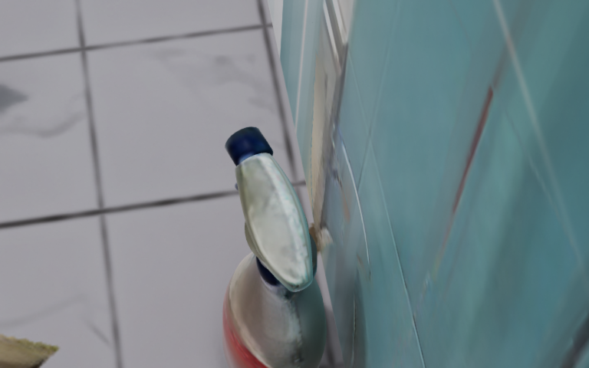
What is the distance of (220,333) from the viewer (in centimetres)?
83.9

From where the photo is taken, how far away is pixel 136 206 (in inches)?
34.78

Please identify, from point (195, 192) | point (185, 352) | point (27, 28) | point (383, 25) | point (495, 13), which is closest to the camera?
point (495, 13)

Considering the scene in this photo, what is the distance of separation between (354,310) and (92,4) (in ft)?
1.252

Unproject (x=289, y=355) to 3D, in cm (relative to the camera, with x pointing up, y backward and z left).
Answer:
(-10.8, -72.8, 0.3)

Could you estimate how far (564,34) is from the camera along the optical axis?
0.313 meters

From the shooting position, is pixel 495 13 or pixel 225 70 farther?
pixel 225 70

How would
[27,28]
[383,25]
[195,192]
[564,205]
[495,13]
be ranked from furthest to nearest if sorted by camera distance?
[27,28] > [195,192] > [383,25] > [495,13] > [564,205]

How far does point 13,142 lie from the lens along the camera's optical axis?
90.5cm

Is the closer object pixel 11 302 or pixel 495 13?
pixel 495 13

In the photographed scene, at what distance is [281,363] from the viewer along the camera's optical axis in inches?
28.89

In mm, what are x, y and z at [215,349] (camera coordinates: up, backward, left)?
(-120, -834, 57)

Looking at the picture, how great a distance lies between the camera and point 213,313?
2.777 feet

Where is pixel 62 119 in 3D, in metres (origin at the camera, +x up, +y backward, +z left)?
(0.051, -0.916, 0.184)

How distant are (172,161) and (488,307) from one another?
507 millimetres

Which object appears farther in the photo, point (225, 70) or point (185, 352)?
point (225, 70)

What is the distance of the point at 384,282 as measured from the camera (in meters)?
0.629

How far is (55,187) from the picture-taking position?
0.888 metres

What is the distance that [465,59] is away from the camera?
412 millimetres

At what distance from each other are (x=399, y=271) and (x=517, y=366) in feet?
0.600

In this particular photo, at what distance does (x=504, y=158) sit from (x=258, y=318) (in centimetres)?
35.5

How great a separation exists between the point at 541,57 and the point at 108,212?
0.590 metres

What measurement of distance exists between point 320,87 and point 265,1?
0.240 m
